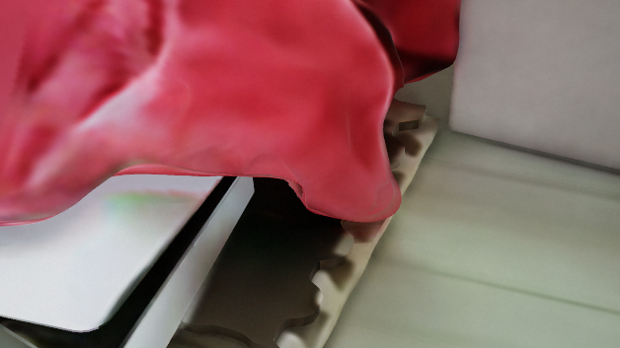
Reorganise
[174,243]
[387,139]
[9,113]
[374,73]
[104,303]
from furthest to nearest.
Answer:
1. [387,139]
2. [374,73]
3. [174,243]
4. [9,113]
5. [104,303]

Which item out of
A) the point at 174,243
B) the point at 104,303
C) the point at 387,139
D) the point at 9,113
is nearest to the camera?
the point at 104,303

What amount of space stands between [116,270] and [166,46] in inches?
5.50

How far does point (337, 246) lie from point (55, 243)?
18.7 cm

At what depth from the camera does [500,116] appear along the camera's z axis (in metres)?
0.771

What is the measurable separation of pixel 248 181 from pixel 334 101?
0.336ft

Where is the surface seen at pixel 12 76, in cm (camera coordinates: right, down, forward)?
(-17.4, -5.7, 56.0)

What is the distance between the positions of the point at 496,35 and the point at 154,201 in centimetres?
30.0

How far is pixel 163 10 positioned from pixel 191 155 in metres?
0.093

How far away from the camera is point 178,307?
585 millimetres

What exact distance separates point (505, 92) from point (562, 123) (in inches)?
1.97

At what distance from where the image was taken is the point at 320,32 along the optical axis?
0.650m

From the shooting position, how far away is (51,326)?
511 millimetres

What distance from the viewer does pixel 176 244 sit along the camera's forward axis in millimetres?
594

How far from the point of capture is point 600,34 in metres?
0.697

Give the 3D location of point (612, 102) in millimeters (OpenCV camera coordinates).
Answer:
(228, -54, 724)

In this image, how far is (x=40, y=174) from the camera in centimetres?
55.9

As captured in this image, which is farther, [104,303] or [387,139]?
[387,139]

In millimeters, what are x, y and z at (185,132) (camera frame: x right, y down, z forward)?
(-75, -25, 573)

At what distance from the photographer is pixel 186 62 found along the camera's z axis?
0.589 metres

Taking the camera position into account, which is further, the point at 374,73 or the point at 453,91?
the point at 453,91

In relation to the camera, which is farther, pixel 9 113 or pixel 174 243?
pixel 174 243

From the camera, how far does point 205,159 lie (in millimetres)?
590
